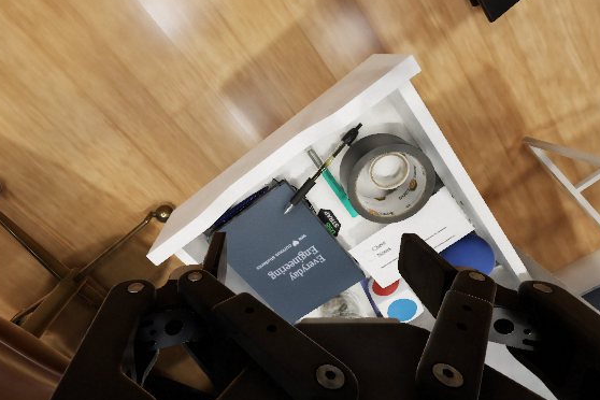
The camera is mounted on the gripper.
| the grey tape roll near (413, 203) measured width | 0.108 m |
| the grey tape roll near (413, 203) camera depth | 0.365 m |
